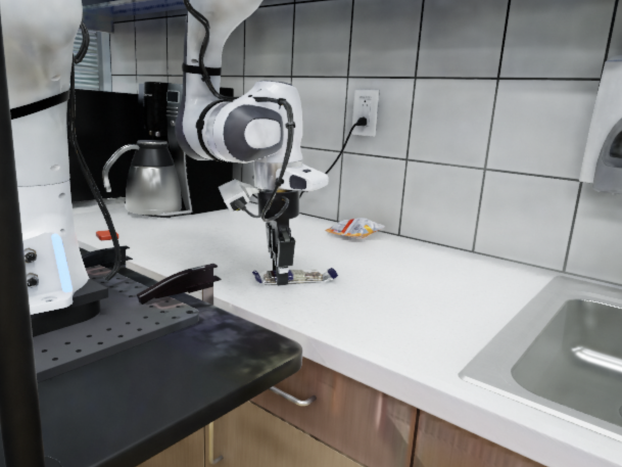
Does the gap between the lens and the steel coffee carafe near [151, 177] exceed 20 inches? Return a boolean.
True
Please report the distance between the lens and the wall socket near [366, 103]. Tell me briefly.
Its depth is about 51 inches.
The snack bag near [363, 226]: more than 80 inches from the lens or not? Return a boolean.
False
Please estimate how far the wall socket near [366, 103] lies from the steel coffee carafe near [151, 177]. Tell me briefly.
24 inches
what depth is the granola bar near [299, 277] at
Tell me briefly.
It's about 36 inches away.
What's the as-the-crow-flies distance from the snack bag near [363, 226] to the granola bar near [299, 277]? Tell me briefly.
Roughly 15 inches in a straight line.
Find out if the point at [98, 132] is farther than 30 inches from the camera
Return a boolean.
True
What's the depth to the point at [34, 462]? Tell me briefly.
Estimated at 14 inches.
